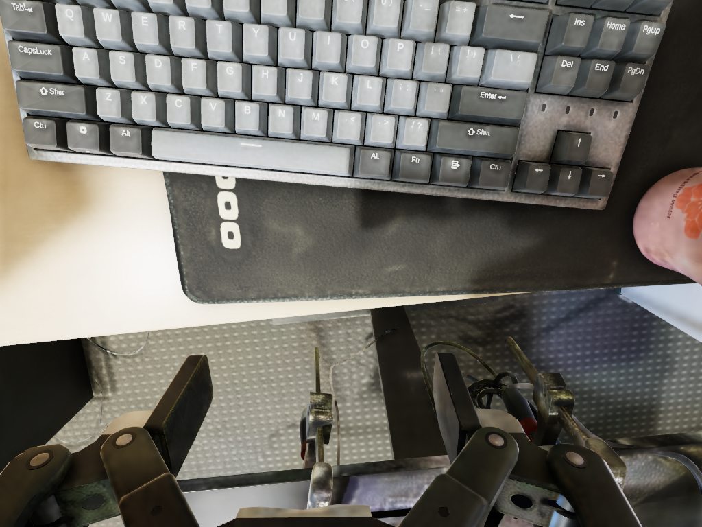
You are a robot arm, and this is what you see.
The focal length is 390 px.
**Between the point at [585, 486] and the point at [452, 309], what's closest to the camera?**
It's the point at [585, 486].

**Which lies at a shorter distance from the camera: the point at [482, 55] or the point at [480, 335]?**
Closer: the point at [482, 55]

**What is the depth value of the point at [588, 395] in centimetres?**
That's 122.2 centimetres.

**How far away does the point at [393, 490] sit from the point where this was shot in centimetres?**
Approximately 36.7 centimetres.

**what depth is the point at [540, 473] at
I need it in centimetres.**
It's about 10.2 centimetres away.

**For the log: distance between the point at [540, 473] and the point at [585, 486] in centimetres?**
1.1 centimetres

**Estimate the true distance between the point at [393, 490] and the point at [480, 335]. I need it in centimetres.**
Looks like 86.1 centimetres.

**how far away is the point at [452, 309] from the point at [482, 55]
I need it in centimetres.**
Around 98.2 centimetres.

